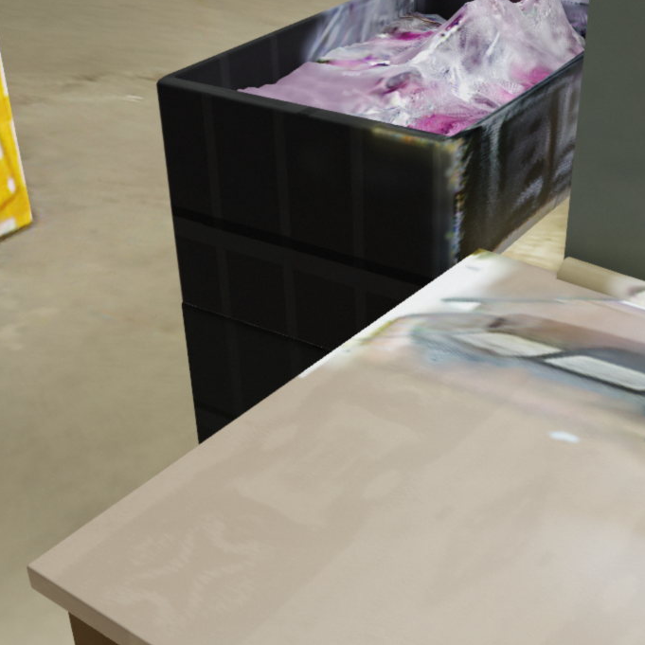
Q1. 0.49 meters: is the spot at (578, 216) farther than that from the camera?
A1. Yep

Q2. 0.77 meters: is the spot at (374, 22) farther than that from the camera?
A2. Yep

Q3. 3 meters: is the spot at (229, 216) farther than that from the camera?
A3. Nope

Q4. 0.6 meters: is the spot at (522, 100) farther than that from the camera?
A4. Yep

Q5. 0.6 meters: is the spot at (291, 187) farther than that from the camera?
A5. Yep

